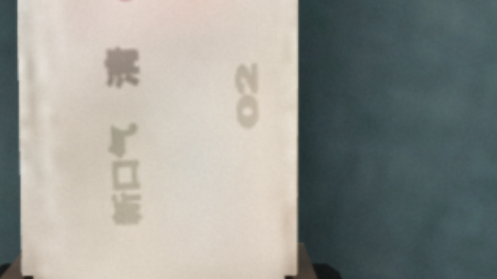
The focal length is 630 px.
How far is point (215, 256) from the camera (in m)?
0.131
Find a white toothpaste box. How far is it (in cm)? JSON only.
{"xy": [106, 74], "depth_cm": 12.9}
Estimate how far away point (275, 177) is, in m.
0.130
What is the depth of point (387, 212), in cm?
19.1
